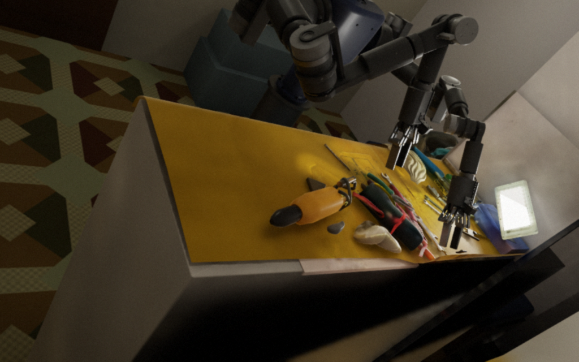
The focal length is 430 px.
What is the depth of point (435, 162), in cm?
175.7
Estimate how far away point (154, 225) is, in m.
0.895
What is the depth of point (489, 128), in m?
1.690
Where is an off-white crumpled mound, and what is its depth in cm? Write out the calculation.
Location: (377, 233)
Edge pixels: (355, 229), (396, 241)
Span in pixels = sqrt((396 - 355)^2 + (241 - 229)^2) = 43 px
Actual span ≈ 10.9 cm
Distance = focal length * actual span / span in pixels = 430 * 10.9 / 43 = 109.0 cm
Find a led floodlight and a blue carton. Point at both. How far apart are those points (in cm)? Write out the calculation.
Led floodlight: pixel (518, 218), depth ≈ 147.4 cm
Blue carton: pixel (491, 232), depth ≈ 150.8 cm
Difference across the image ≈ 9.4 cm
Depth difference = 150.8 - 147.4 = 3.4 cm
Distance = sqrt(difference across the image^2 + depth difference^2) = sqrt(9.4^2 + 3.4^2) = 10.0 cm
